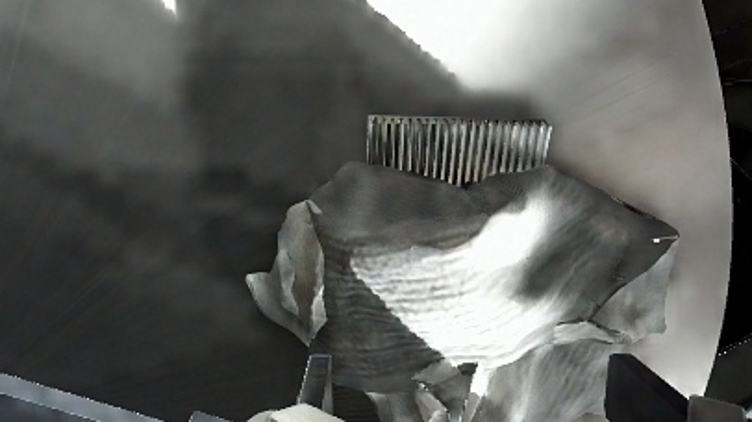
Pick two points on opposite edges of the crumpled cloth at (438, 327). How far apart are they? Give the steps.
True size ≈ 14.5 cm
Endpoints: (379, 419), (545, 164)
Apparent size = sqrt((545 - 379)^2 + (419 - 164)^2) = 304 px
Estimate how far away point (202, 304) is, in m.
0.272
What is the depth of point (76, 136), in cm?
22.5
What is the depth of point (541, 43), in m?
0.211
